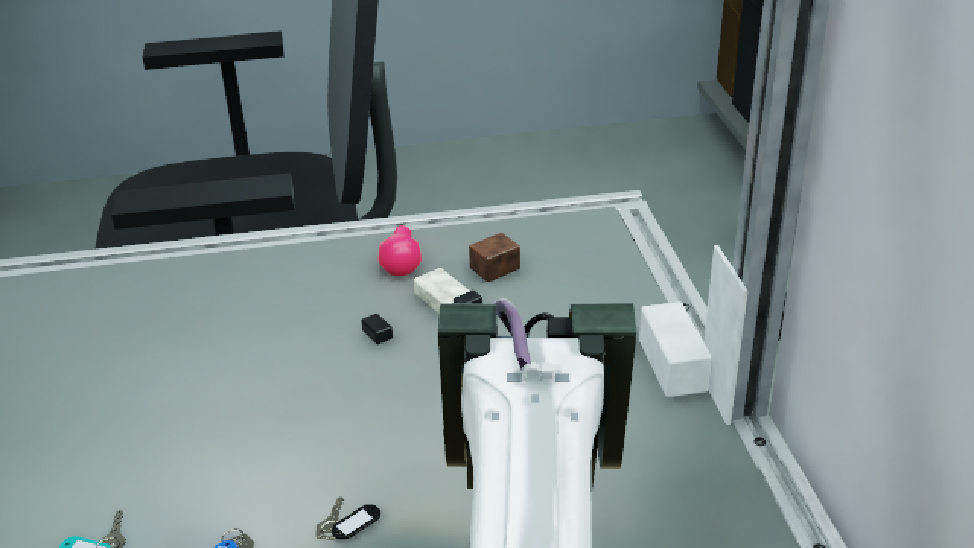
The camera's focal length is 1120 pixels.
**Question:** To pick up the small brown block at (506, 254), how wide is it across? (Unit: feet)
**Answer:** 0.2 ft

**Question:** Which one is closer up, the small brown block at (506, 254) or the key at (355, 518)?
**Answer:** the key

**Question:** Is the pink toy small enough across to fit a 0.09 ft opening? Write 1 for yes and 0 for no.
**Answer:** 0

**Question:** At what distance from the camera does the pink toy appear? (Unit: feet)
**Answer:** 4.4 ft

